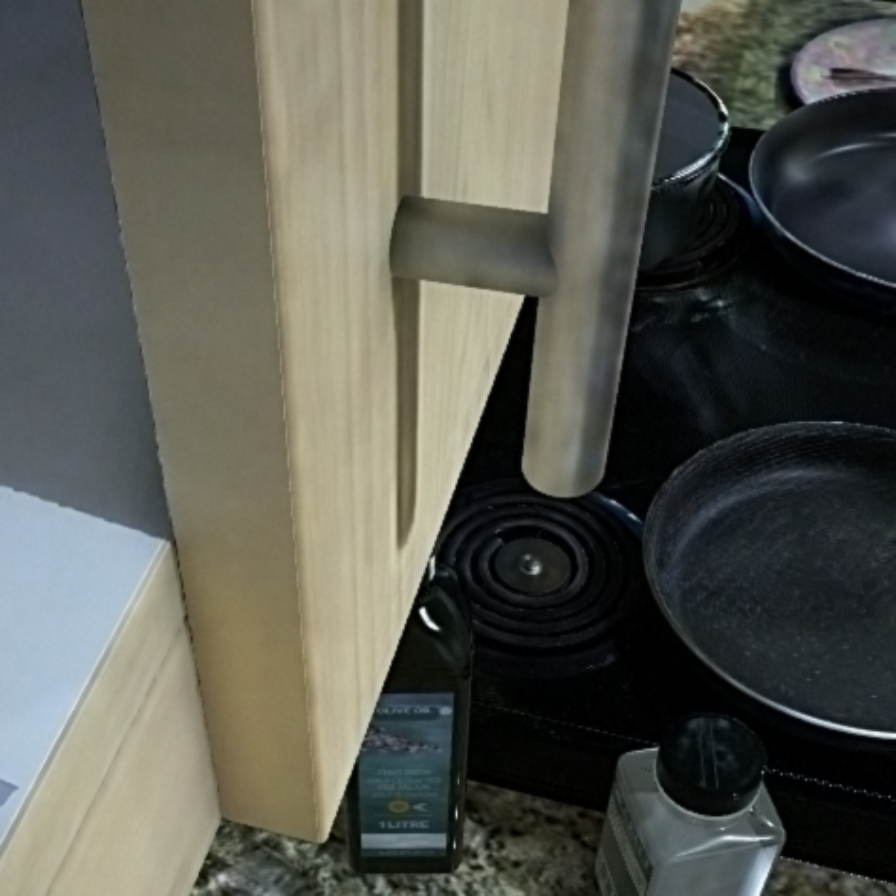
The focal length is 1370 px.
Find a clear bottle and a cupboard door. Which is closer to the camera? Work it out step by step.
Clear bottle: at (677, 859), depth: about 73.0 cm
Cupboard door: at (445, 172), depth: about 20.2 cm
Comparison: 20.2 < 73.0
Answer: cupboard door
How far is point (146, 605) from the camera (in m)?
0.173
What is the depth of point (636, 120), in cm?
15.5
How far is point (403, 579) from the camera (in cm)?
23.9
